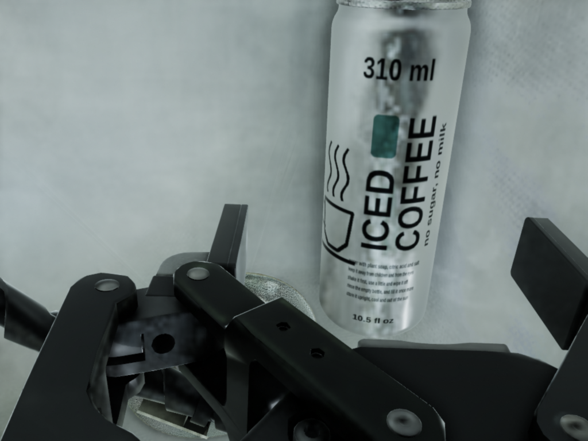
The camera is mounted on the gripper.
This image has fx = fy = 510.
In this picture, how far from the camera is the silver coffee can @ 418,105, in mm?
200 mm

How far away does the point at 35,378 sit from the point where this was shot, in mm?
82 mm

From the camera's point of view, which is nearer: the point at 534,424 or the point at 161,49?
the point at 534,424

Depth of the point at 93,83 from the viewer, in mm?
209 mm

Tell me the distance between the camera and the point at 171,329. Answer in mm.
110 mm

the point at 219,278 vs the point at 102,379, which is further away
the point at 219,278

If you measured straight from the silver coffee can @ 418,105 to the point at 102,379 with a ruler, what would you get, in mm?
156 mm

